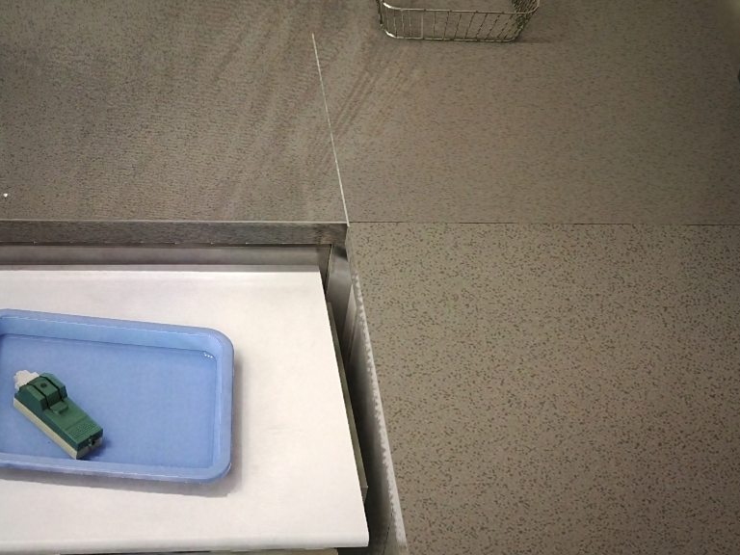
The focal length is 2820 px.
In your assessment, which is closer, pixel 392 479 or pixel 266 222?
pixel 392 479

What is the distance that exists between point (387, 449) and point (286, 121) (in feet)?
1.961

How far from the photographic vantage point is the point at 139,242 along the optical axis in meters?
3.675

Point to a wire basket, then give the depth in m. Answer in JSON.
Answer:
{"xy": [382, 15], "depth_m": 3.971}

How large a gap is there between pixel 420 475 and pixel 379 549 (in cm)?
26.0

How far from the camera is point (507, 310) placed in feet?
11.866

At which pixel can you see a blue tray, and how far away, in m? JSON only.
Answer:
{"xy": [112, 377], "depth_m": 3.575}

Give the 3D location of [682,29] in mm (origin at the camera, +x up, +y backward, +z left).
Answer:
(361, -4095, -455)

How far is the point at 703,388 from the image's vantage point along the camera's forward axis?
3.561m

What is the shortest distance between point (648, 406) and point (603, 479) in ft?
0.482

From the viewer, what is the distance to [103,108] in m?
3.799

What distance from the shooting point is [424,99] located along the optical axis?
3.901 m

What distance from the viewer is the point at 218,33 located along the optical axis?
3947 mm

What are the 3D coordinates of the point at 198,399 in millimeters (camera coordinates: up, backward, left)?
(-154, -3567, 216)

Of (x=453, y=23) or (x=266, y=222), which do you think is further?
(x=453, y=23)

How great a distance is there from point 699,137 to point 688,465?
0.632 metres

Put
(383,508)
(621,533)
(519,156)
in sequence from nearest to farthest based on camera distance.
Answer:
(621,533)
(383,508)
(519,156)

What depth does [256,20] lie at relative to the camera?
3978 mm

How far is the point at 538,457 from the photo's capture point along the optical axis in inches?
135.30
